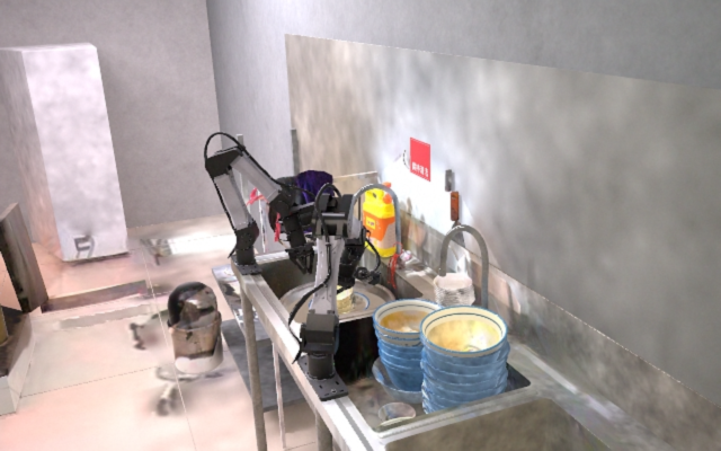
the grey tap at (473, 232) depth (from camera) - 5.5 feet
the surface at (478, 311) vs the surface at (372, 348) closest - the surface at (478, 311)
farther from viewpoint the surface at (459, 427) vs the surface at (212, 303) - the surface at (212, 303)
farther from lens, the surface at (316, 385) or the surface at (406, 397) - the surface at (406, 397)
